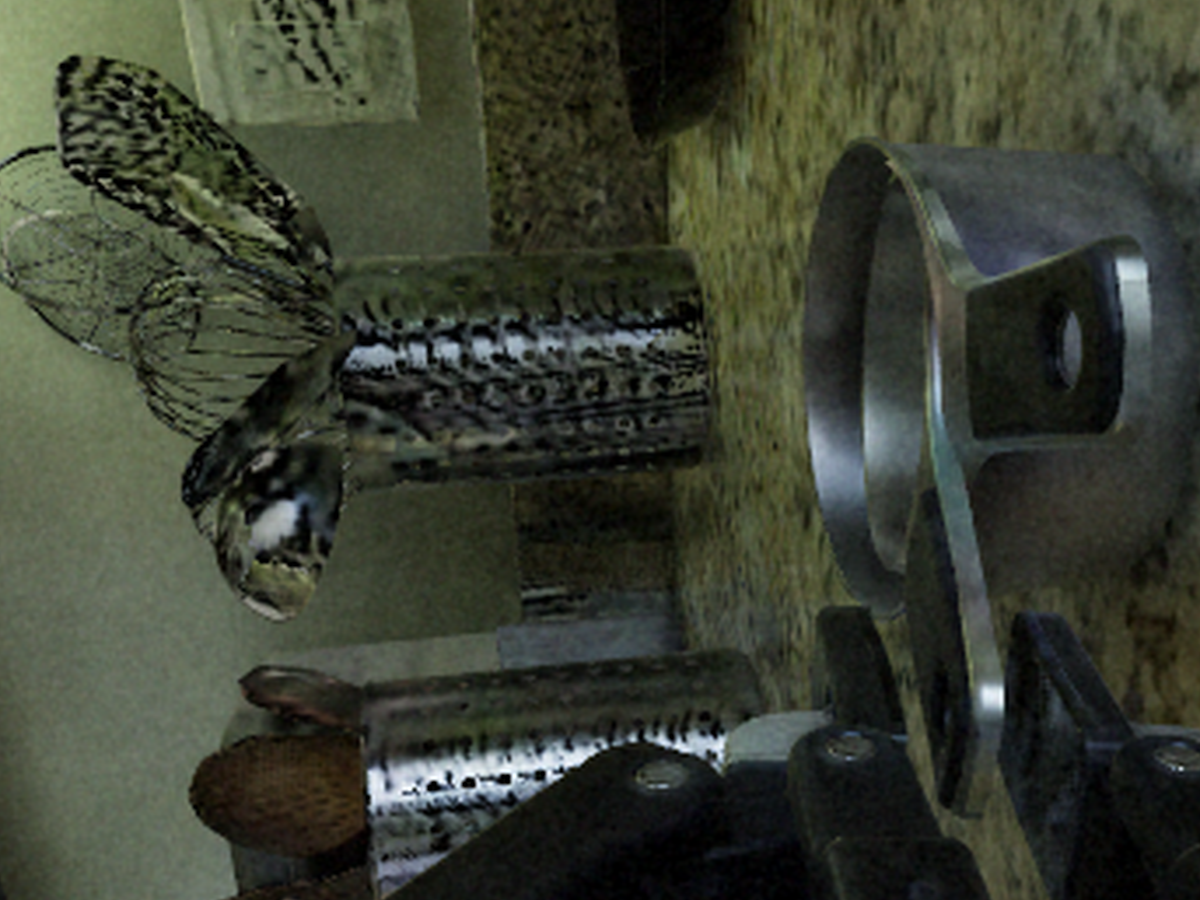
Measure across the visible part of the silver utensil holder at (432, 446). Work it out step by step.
True span ≈ 11.5 cm
Edge pixels: (518, 252), (526, 482)
Span in the image = sqrt((526 - 518)^2 + (482 - 252)^2) = 230 px
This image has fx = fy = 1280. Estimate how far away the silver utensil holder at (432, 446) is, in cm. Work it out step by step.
Depth = focal length * true span / span in the image = 1280 * 11.5 / 230 = 64.0 cm
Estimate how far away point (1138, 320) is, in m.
0.135
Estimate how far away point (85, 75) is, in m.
0.572
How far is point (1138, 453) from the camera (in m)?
0.209
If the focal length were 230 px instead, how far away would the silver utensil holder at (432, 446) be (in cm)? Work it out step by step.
Depth = focal length * true span / span in the image = 230 * 11.5 / 230 = 11.5 cm
